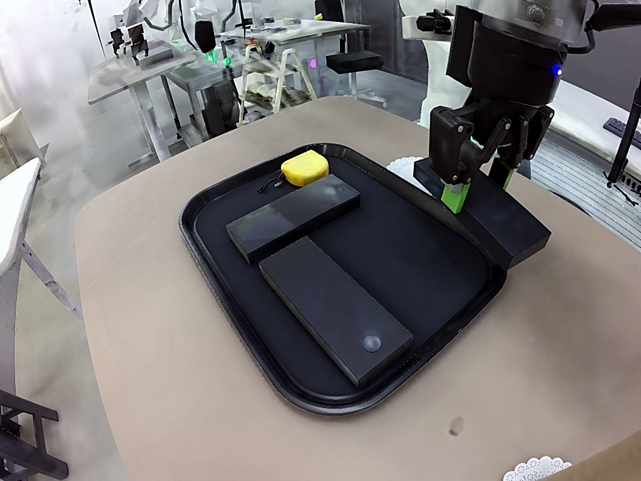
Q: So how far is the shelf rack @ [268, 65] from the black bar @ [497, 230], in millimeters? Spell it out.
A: one thousand six hundred fifty-one millimetres
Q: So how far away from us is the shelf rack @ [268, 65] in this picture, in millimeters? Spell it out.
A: one thousand five hundred sixty-three millimetres
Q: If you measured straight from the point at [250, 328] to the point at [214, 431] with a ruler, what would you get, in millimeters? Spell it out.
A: ninety-eight millimetres
